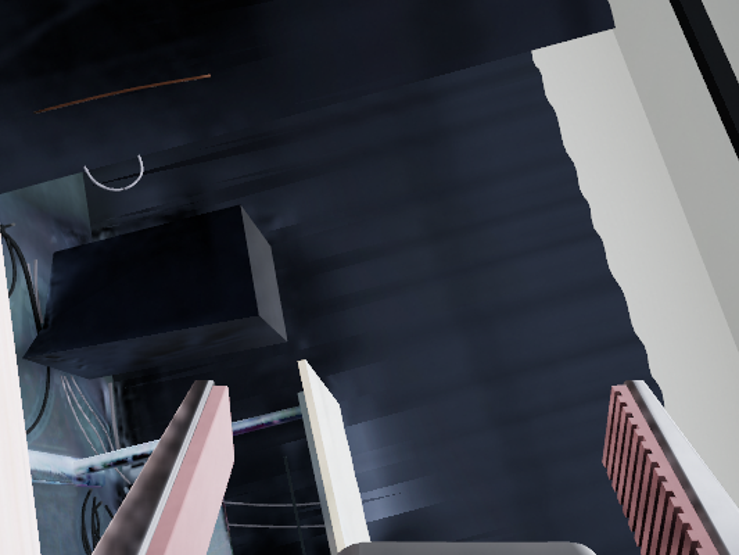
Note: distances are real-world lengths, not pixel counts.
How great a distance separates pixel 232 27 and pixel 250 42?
0.06 metres

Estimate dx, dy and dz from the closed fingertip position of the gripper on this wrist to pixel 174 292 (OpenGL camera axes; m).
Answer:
(-0.528, -0.013, -1.907)

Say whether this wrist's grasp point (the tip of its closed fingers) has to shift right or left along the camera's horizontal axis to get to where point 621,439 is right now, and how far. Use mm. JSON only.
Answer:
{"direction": "right", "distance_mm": 40}

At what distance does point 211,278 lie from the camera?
2.10 metres

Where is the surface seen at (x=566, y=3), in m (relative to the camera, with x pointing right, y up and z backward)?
(0.478, 0.665, -1.895)

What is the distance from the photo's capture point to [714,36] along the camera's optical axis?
152.3 cm

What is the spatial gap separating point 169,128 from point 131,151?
10.9cm

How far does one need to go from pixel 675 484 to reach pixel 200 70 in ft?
6.38

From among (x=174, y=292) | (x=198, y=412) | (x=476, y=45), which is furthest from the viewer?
(x=174, y=292)

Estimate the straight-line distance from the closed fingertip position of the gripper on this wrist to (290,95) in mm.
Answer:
1798

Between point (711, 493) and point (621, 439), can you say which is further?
point (621, 439)

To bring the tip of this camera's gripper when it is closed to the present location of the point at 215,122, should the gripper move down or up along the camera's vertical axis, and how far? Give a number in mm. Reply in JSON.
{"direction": "up", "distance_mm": 401}

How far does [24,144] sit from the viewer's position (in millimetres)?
1942

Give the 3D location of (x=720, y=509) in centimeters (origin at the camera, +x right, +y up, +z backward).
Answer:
(5.7, -3.8, -12.6)

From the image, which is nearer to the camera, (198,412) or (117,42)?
(198,412)

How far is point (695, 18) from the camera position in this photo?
1538mm

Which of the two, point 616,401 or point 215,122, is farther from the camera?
point 215,122

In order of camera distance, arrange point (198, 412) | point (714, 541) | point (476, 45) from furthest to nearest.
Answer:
point (476, 45)
point (198, 412)
point (714, 541)

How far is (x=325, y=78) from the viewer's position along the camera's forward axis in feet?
6.26

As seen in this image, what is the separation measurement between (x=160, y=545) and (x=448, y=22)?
1931 millimetres

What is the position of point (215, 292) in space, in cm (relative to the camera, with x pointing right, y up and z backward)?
(-40.8, -3.9, -209.1)

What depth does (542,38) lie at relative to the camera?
6.185 feet

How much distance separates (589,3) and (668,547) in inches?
76.87

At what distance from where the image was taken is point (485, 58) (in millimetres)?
1890

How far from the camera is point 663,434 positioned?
14.6cm

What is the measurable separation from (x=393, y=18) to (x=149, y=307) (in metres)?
0.97

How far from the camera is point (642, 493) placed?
144 millimetres
